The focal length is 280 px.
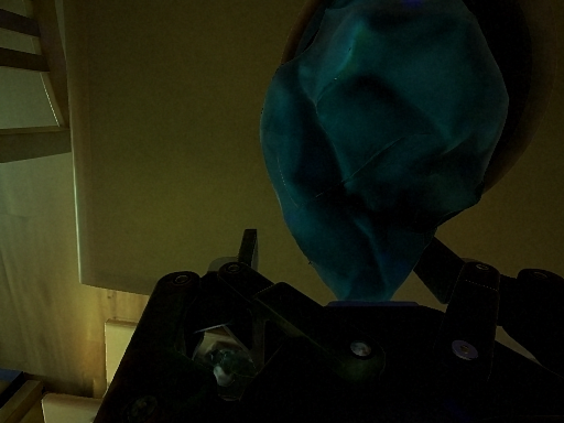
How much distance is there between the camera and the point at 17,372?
1.320m

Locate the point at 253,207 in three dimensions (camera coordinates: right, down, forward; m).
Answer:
(-0.026, -0.004, 0.262)

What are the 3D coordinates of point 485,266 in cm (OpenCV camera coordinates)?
(8.1, 2.2, 11.1)

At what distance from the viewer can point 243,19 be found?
21.0cm

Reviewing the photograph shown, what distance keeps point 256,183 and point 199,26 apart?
5.02 inches

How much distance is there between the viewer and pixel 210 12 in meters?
0.208

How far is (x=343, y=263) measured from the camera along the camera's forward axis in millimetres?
127

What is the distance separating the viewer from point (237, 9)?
0.208 meters

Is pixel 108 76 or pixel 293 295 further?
pixel 108 76

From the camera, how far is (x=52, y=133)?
1.315 feet

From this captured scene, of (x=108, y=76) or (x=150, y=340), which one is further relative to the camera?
(x=108, y=76)

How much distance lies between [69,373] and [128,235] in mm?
1564

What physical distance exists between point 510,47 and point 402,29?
8.2cm

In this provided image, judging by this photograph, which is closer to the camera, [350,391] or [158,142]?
[350,391]

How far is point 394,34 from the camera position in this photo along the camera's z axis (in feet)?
0.225

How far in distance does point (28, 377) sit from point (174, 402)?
191.3 cm

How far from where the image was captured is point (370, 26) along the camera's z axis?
66 mm
